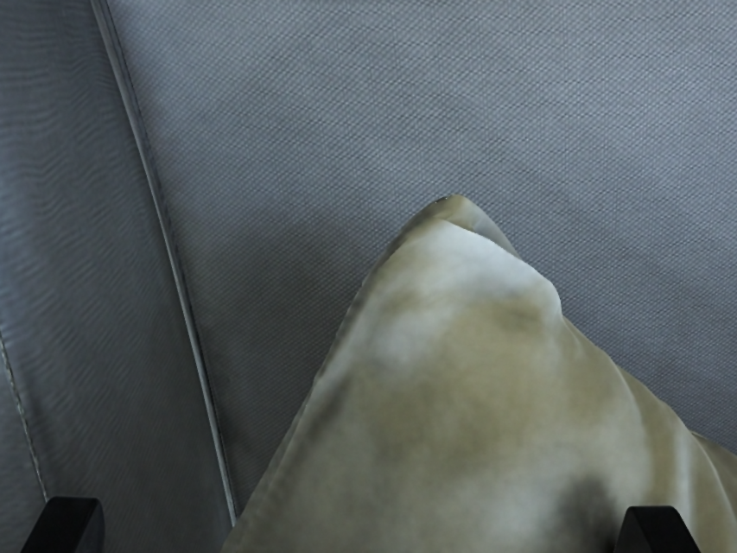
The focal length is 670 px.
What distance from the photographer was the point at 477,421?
116mm

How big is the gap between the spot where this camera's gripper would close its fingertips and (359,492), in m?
0.003

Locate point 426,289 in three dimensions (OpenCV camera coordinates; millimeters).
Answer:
(11, 2, 124)

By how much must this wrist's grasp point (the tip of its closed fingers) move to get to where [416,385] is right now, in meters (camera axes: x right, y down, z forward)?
(0.010, -0.017, 0.002)

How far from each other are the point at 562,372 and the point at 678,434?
3.3cm

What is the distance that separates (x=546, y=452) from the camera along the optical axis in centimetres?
11.4

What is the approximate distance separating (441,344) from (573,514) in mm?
36

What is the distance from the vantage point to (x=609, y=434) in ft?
0.397

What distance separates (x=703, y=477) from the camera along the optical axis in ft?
0.446

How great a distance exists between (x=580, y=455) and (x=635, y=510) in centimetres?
1.6

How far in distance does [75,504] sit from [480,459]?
0.065 metres

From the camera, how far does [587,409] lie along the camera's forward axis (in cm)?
12.1

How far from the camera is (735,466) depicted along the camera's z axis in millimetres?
155

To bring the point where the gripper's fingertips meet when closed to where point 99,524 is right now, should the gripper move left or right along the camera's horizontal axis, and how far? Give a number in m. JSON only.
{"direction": "left", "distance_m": 0.042}

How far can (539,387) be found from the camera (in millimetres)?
119

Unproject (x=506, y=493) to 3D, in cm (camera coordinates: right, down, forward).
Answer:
(2.3, 3.6, 11.1)

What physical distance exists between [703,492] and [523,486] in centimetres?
4.6

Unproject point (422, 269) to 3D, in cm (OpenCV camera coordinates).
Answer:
(1.0, -0.1, 12.5)

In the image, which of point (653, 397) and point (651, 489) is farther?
point (653, 397)

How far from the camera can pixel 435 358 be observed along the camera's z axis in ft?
0.397

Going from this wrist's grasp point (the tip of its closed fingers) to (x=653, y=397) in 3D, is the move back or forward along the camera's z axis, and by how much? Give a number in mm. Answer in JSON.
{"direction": "forward", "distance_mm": 23}

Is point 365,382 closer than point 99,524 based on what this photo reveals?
No

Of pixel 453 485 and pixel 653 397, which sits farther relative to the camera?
pixel 653 397

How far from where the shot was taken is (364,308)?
0.423ft
